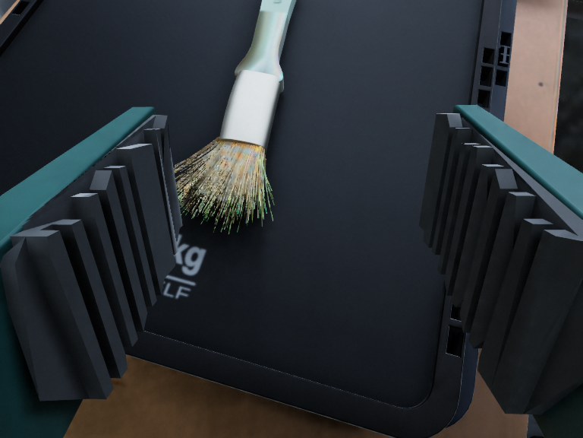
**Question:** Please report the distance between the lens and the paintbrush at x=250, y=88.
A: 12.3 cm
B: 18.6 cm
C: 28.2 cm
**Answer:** B

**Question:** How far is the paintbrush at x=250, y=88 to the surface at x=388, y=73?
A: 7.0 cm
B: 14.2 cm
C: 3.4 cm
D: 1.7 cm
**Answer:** A

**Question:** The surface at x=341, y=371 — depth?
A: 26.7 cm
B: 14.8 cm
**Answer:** B

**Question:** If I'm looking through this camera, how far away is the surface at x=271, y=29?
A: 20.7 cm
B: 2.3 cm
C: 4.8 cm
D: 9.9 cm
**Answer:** A

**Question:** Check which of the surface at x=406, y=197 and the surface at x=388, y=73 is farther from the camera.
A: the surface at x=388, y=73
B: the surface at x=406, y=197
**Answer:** A

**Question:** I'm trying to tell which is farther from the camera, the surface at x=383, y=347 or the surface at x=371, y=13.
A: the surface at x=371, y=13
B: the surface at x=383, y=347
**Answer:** A

